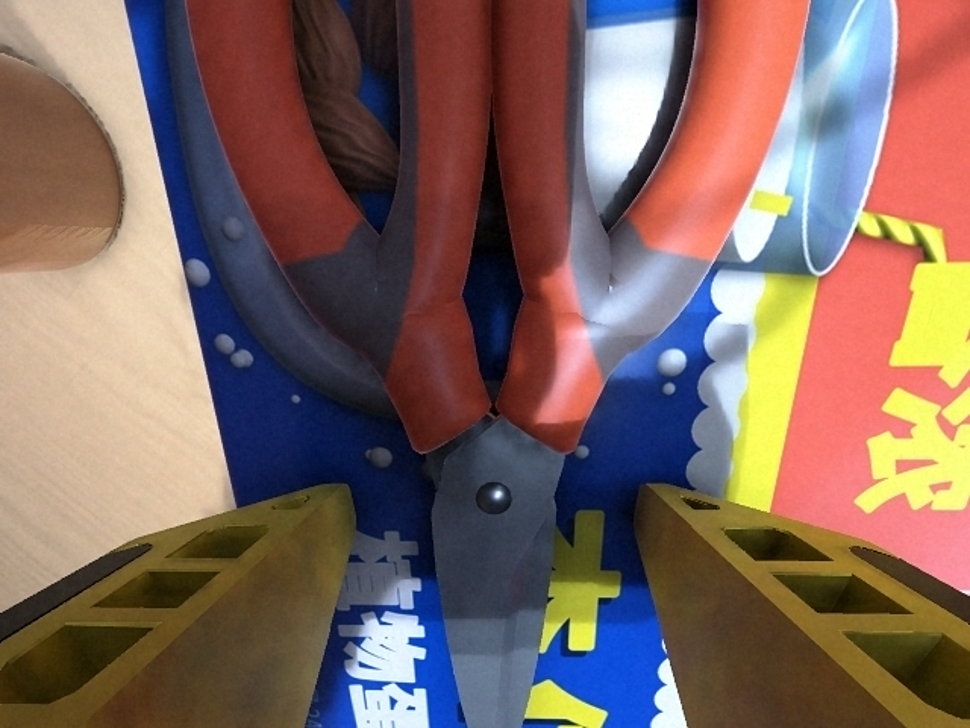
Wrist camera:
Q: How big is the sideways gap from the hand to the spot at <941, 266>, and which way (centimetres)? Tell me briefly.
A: Approximately 8.5 cm to the right.
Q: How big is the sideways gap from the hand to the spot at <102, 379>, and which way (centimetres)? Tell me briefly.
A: Approximately 23.1 cm to the left.
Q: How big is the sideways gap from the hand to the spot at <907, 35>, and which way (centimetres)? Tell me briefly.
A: Approximately 6.8 cm to the right.
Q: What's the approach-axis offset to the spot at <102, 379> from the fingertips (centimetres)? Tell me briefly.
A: 13.6 cm ahead.
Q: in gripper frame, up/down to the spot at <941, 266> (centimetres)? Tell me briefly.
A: Estimate: 5.2 cm up.
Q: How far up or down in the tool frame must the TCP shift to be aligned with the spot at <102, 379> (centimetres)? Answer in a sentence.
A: Move the gripper 4.5 cm down.
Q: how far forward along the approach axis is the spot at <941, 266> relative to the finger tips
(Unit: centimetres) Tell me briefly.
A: Still 1.0 cm.
